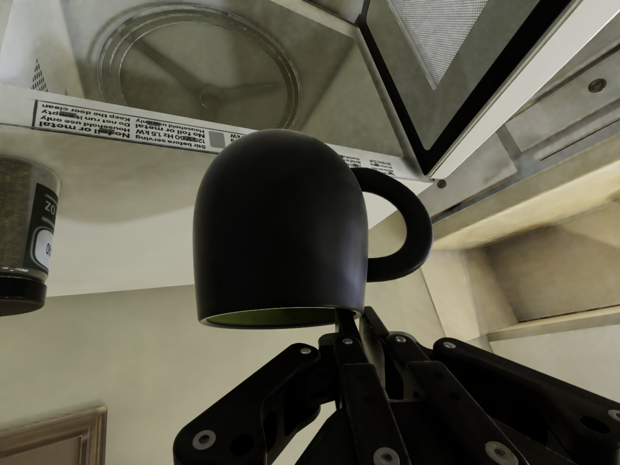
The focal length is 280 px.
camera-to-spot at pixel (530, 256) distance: 49.5 inches
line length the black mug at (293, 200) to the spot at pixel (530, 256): 59.3 inches
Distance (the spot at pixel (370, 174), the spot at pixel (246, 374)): 22.4 inches
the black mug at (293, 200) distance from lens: 5.0 inches
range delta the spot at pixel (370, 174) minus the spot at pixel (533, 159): -26.2 inches
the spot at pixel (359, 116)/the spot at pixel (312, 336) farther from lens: the spot at pixel (312, 336)
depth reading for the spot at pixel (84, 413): 17.2 inches
